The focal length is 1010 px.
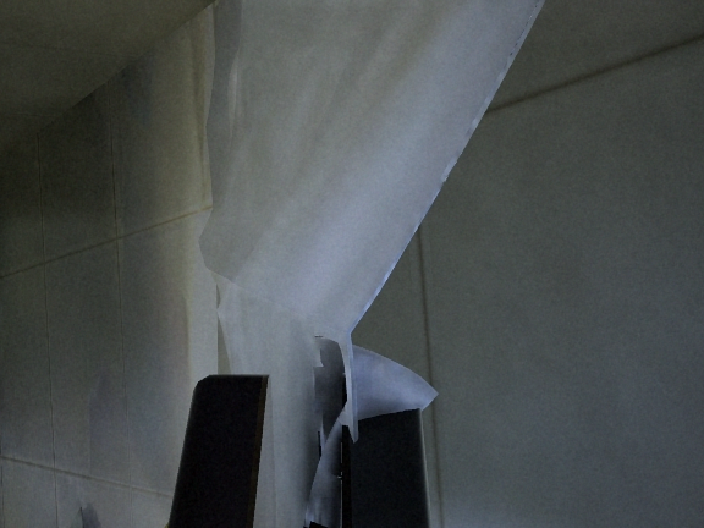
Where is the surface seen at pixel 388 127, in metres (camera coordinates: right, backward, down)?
(0.004, -0.108, -0.015)

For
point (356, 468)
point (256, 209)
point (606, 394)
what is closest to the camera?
point (356, 468)

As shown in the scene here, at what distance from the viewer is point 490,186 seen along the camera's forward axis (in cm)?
23.9

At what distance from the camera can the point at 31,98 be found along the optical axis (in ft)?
1.55

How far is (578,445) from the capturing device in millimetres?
217

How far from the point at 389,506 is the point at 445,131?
0.03 metres

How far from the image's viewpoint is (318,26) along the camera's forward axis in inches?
6.92

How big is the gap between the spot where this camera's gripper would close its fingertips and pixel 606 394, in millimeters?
127

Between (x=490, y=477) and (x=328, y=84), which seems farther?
(x=490, y=477)

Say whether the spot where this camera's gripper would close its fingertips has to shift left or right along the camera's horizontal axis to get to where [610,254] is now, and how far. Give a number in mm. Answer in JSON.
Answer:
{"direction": "right", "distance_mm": 57}

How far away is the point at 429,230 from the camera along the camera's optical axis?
25.9cm

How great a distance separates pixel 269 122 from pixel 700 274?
3.40 inches

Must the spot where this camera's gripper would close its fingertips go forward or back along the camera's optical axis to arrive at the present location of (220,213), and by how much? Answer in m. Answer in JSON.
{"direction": "forward", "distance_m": 0.107}

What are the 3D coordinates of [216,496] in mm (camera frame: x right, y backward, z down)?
(-10, -78, 18)

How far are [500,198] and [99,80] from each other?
268 mm

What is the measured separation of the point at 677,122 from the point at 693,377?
4.9 cm

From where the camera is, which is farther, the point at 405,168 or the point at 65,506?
the point at 65,506

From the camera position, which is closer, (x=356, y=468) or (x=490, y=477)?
(x=356, y=468)

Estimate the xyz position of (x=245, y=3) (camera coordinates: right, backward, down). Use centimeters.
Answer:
(-2.3, -21.8, -5.7)

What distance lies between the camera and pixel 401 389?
86 millimetres

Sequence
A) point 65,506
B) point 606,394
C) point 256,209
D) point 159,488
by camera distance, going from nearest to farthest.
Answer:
point 256,209, point 606,394, point 159,488, point 65,506

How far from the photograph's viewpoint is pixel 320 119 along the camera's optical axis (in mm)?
154

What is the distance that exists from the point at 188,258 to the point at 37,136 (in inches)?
8.03

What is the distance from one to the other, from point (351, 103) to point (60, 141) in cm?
40.0

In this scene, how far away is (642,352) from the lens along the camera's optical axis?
7.95 inches

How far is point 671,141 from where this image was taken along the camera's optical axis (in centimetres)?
19.5

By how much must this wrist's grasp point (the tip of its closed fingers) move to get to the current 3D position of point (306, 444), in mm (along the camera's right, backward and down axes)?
(-1, -1, 0)
